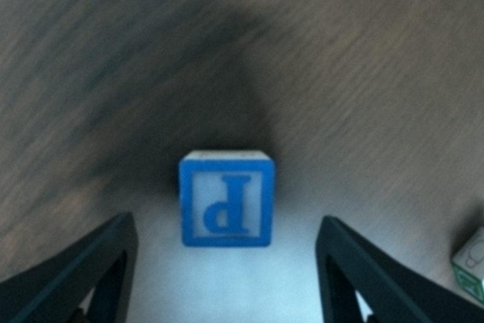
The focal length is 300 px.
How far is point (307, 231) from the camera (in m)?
0.125
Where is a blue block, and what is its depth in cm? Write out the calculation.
Pixel: (215, 212)
Edges: (180, 199), (273, 199)
Apparent span = 273 - 180 = 93 px
Actual span ≈ 3.0 cm
Depth = focal length * actual span / apparent span = 300 * 3.0 / 93 = 9.7 cm
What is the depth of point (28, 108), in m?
0.124
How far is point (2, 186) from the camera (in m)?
0.128
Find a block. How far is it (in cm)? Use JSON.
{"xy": [477, 259], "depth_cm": 10.8}
